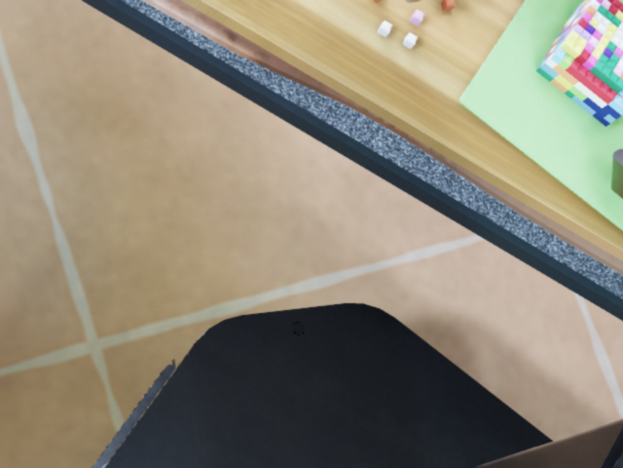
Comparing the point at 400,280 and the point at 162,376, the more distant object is the point at 400,280.
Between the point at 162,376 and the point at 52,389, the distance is 0.16 m.
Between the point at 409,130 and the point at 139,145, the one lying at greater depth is the point at 139,145.
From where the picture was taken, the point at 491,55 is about 1.24 m away.
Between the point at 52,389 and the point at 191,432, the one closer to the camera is the point at 191,432.
